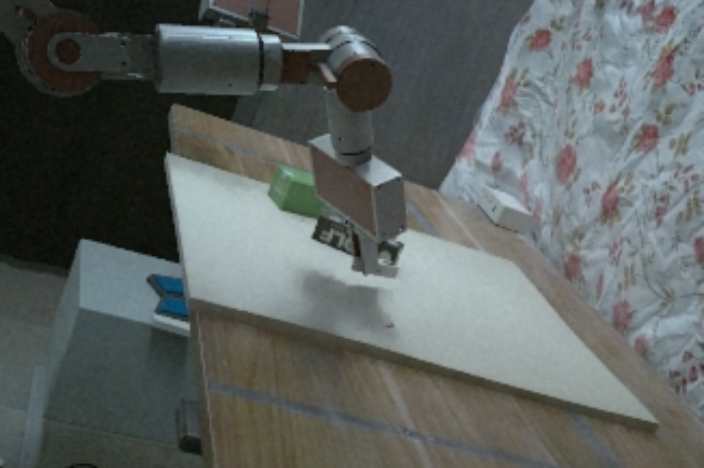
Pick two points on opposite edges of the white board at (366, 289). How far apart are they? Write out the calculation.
Actual span ≈ 61.7 cm
Endpoints: (175, 230), (602, 363)
Span in the image = sqrt((602 - 175)^2 + (363 - 230)^2) = 447 px
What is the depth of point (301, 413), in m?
1.12
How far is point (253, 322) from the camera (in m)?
1.29
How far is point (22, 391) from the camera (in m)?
2.79
